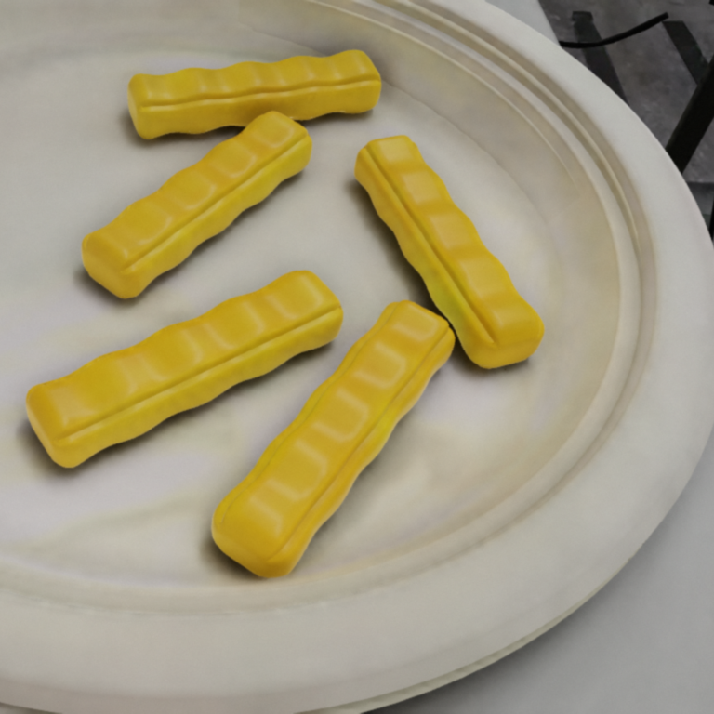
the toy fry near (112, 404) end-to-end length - 0.05 m
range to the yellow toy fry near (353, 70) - 0.19 m
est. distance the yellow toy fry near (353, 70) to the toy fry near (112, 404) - 0.10 m
